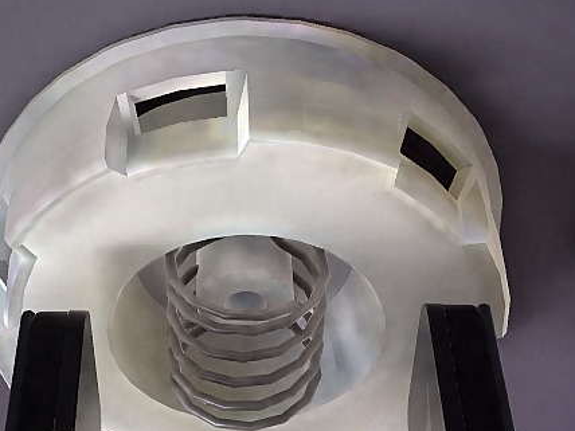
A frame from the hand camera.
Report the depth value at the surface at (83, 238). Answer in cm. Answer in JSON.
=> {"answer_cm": 13.6}
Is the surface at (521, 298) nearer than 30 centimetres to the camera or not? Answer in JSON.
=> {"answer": true}
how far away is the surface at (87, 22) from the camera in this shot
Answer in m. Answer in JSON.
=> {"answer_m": 0.138}
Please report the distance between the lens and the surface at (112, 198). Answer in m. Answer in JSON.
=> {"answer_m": 0.132}
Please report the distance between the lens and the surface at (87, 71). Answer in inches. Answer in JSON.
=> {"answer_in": 5.5}
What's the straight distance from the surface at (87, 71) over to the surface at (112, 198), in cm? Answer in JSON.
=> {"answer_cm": 1.7}
